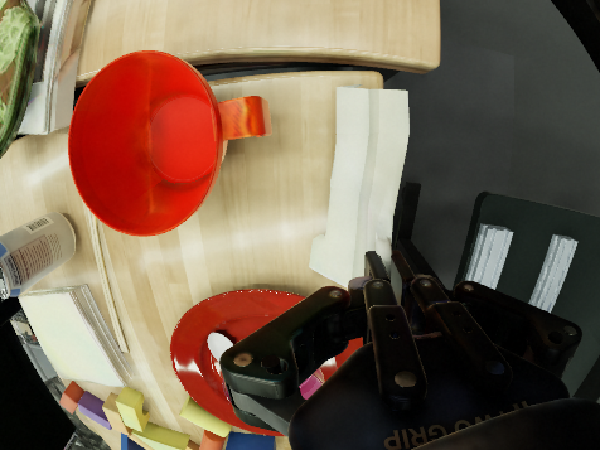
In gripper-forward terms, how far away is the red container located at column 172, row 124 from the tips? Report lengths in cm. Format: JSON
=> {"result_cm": 11.5}
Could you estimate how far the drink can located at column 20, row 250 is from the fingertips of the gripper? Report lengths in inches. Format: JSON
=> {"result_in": 13.3}
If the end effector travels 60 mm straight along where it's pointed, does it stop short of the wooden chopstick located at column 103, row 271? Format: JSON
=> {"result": true}
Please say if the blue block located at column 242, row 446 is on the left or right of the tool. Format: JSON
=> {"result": "left"}
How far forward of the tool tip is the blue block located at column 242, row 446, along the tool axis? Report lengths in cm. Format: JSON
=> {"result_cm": 9.2}
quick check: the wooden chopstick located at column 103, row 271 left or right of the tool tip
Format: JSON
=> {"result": "left"}
